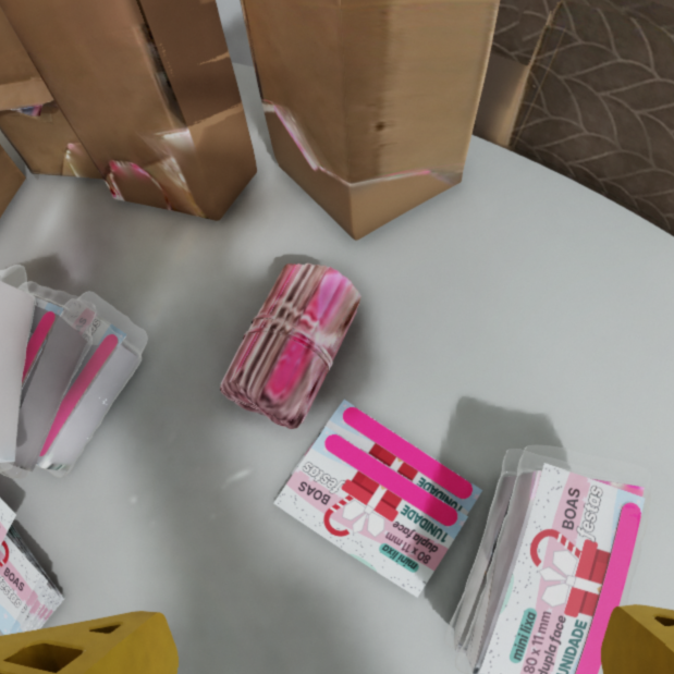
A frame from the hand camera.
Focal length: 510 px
> Please tell me whether the printed card at (x=413, y=549) or the spot at pixel (x=94, y=645) is farther from the camera. Answer in a sentence.
Of the printed card at (x=413, y=549) and the spot at pixel (x=94, y=645), the one sitting further away is the printed card at (x=413, y=549).
> What distance separates the spot at pixel (x=339, y=99) from the camera? Answer in a sentence.
The spot at pixel (x=339, y=99) has a depth from the camera of 0.215 metres.
> distance camera the spot at pixel (x=620, y=151)
Answer in a sentence.
In this image, the depth of the spot at pixel (x=620, y=151) is roughly 0.312 metres.
> I'd like to know which is nearer the camera: the spot at pixel (x=80, y=176) or the spot at pixel (x=277, y=38). Answer in a sentence.
Between the spot at pixel (x=277, y=38) and the spot at pixel (x=80, y=176), the nearer to the camera turns out to be the spot at pixel (x=277, y=38).
> Can you tell how far the spot at pixel (x=58, y=5) is from the camera? Answer in a sentence.
The picture puts the spot at pixel (x=58, y=5) at a depth of 0.189 metres.
> Quick check: how far is the printed card at (x=413, y=549) from the spot at pixel (x=620, y=151)? Answer in a sentence.
Measured point to point, the printed card at (x=413, y=549) and the spot at pixel (x=620, y=151) are 0.302 metres apart.
> distance from camera to the spot at pixel (x=8, y=10)? Answer in a sentence.
In camera coordinates, the spot at pixel (x=8, y=10) has a depth of 0.194 metres.
